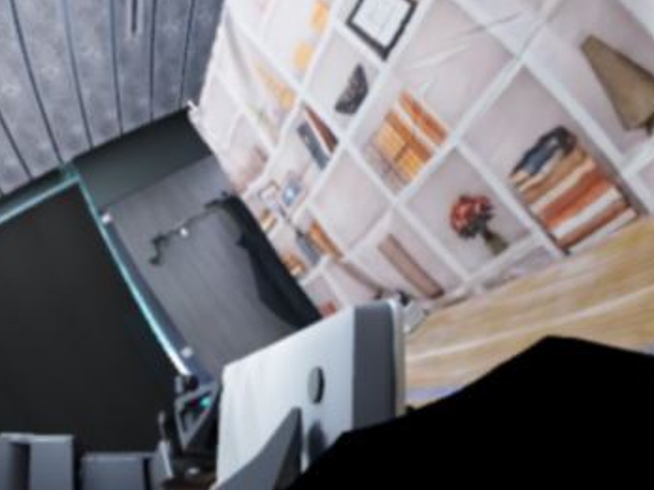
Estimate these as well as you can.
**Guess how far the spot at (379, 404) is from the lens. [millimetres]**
approximately 100 millimetres

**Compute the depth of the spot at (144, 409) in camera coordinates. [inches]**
approximately 66.0 inches

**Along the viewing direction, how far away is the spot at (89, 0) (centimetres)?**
approximately 116.6 centimetres

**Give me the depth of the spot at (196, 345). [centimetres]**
approximately 189.5 centimetres

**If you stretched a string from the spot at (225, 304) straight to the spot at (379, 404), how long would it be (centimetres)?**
approximately 201.4 centimetres

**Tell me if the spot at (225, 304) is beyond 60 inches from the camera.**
yes

